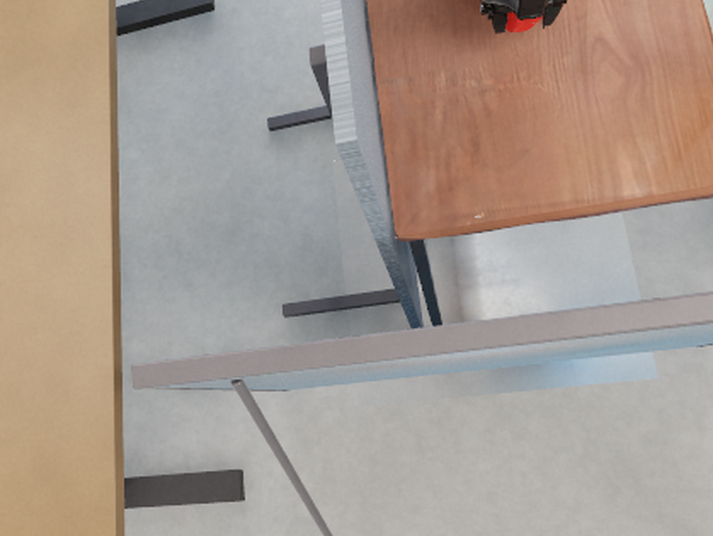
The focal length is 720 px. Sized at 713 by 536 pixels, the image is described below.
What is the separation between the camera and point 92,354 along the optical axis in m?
0.950

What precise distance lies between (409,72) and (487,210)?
8.83 inches

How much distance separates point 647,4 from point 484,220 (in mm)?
337

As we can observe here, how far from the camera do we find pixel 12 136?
1.076m

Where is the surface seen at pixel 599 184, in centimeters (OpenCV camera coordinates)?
(28.4, -9.7, 92.2)

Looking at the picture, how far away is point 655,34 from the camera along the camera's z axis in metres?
0.966

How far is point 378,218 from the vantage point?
848 mm

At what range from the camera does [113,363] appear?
0.942 m

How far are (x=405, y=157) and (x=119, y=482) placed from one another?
22.52 inches

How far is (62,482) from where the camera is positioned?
90.4 cm

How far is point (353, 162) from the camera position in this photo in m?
0.699

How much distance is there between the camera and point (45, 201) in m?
1.033

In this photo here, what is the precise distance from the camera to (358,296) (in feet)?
5.437

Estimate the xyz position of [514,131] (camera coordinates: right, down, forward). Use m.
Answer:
(0.194, -0.169, 0.958)

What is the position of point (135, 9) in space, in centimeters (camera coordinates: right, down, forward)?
(-61.9, -72.4, 197.6)
